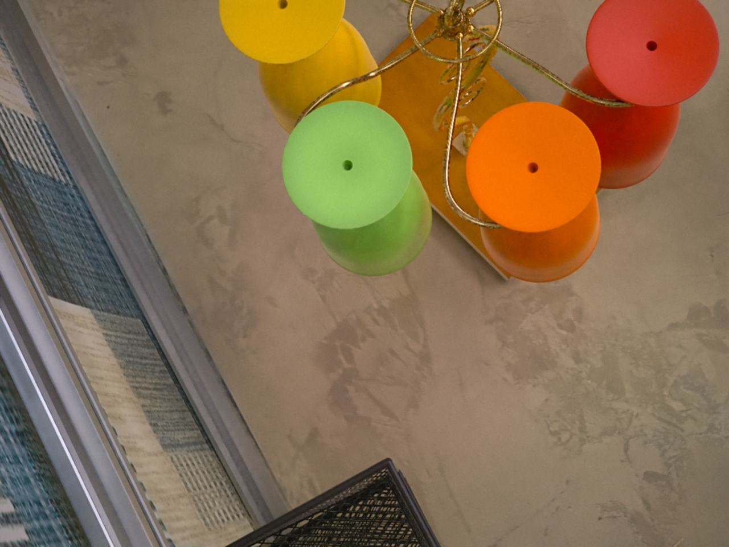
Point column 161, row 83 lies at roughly 1062 mm from the camera.
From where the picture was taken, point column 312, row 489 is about 986 mm away.
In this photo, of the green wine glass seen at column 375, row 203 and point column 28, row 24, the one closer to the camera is the green wine glass seen at column 375, row 203.
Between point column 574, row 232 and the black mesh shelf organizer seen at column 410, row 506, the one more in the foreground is the black mesh shelf organizer seen at column 410, row 506.
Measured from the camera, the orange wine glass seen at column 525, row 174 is 666 mm away.
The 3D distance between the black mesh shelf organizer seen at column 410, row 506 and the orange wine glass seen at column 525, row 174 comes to 197 mm.
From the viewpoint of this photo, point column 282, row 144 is 1040 mm away.
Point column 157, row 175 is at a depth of 1047 mm.
